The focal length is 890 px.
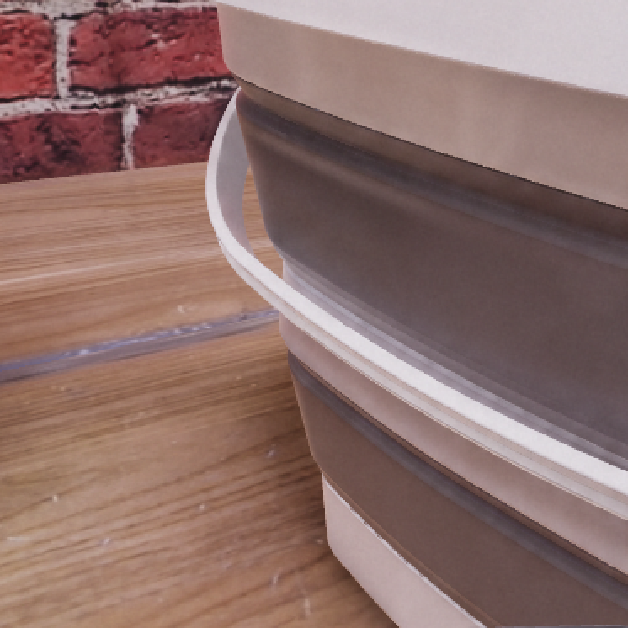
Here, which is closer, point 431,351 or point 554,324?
point 554,324

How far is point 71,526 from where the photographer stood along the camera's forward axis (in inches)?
12.23

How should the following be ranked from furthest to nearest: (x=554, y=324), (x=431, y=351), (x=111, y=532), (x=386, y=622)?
1. (x=111, y=532)
2. (x=386, y=622)
3. (x=431, y=351)
4. (x=554, y=324)

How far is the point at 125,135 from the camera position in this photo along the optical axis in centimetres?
66.7

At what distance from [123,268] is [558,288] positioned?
1.257 feet

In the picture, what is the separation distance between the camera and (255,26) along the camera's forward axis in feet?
0.64

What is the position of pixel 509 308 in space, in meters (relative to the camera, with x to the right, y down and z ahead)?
(0.037, -0.001, 0.168)

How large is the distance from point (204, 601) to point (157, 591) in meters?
0.02

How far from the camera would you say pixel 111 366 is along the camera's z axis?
1.341 ft

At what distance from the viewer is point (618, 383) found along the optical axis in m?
0.16

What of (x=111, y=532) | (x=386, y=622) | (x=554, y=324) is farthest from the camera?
(x=111, y=532)

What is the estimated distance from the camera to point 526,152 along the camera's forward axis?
0.15 metres

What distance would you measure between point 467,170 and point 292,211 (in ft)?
0.23

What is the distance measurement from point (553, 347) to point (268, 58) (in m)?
0.09

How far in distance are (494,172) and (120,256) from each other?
396 mm

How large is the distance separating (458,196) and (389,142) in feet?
0.06

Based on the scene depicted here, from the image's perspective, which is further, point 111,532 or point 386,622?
point 111,532

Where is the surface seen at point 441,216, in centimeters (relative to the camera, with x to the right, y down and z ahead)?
(2.5, -1.9, 17.0)

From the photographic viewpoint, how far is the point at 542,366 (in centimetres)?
16.9

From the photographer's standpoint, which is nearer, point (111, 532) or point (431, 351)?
point (431, 351)

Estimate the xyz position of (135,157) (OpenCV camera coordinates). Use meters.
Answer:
(-0.137, -0.120, 0.679)

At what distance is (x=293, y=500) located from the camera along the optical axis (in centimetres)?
32.8

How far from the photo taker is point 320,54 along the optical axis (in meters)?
0.17
